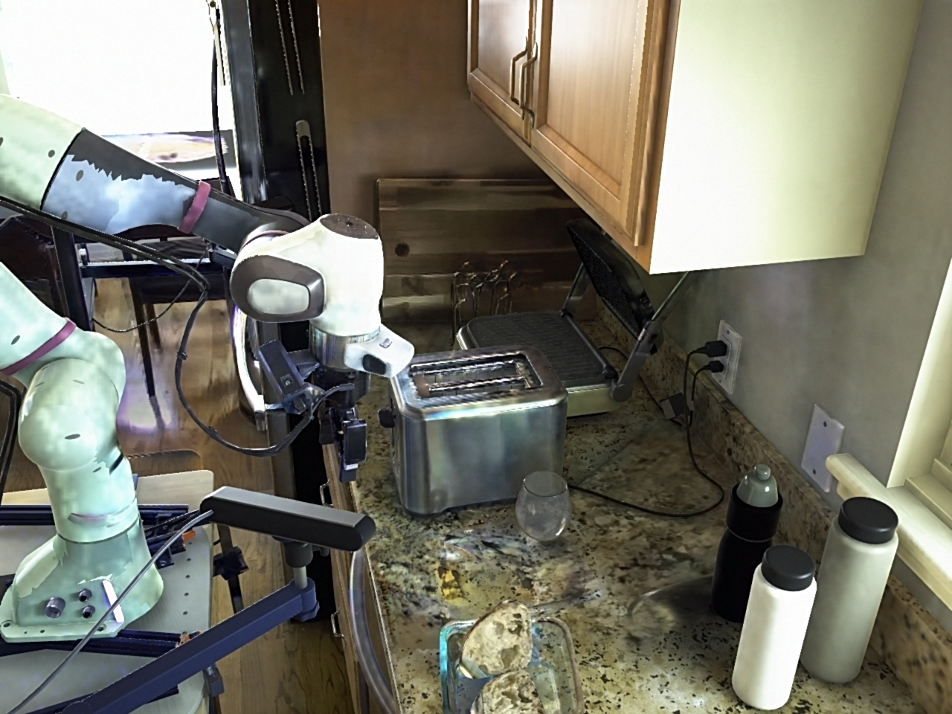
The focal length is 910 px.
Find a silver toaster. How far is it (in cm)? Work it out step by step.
Position in the image: (446, 403)
Edges: (389, 441), (566, 412)
Apparent span = √((566 − 389)² + (441 − 412)²) = 179 px
Actual span ≈ 29.2 cm
Depth = focal length × actual span / apparent span = 910 × 29.2 / 179 = 148.4 cm
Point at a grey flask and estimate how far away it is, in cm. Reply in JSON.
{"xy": [839, 594], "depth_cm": 109.7}
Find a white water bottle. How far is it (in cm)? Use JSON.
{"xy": [754, 678], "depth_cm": 110.2}
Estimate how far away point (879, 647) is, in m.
1.20
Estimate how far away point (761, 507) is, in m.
1.16
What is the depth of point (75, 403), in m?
1.10
